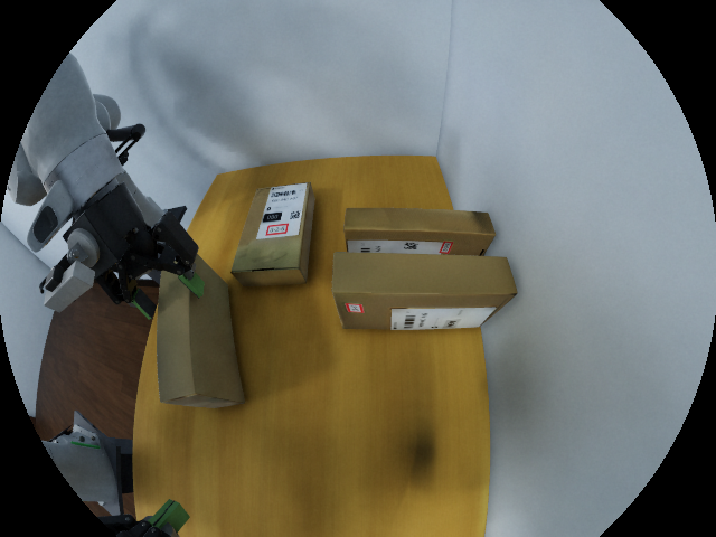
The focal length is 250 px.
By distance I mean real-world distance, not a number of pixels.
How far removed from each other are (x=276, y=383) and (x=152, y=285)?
1.640 meters

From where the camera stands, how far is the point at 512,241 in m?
0.245

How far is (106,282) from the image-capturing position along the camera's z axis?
192 millimetres

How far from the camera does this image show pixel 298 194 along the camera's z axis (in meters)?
0.438

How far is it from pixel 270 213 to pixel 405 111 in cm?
36.3

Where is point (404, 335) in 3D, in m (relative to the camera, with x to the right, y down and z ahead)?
(0.066, 0.094, 0.338)

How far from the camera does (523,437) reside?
180 millimetres

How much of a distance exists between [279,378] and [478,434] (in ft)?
0.941

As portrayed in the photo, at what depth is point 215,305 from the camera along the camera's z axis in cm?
32.5

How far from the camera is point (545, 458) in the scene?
0.133m

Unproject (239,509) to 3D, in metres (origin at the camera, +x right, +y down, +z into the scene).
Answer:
(-0.169, 0.346, 0.206)

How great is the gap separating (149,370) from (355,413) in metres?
0.385

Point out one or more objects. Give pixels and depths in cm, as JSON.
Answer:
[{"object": "brown flat box", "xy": [273, 260], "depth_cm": 36.4}]

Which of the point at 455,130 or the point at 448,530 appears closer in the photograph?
the point at 448,530

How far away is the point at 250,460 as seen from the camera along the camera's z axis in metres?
0.251

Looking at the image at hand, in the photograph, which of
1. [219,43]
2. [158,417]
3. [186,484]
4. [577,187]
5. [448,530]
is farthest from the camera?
[219,43]

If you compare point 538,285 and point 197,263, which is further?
point 197,263

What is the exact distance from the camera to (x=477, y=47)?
0.743ft
